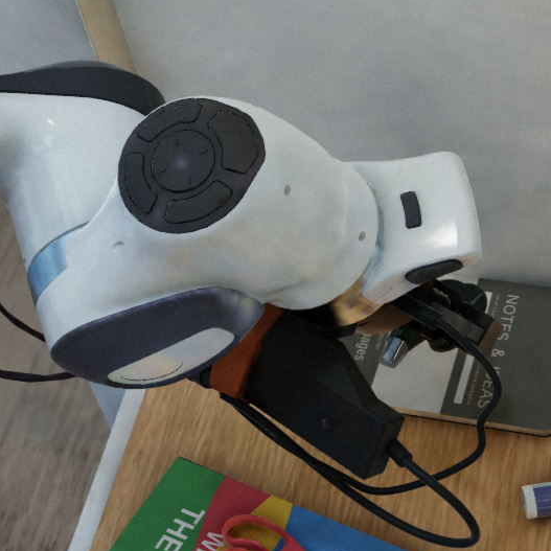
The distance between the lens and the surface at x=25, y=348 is two hundred eight centimetres.
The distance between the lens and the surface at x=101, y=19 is ninety-two centimetres.
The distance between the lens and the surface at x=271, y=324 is eighty centimetres.
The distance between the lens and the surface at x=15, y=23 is ninety-four centimetres.
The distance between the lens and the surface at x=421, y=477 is seventy-five centimetres.
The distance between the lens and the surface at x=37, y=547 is one hundred eighty-five centimetres.
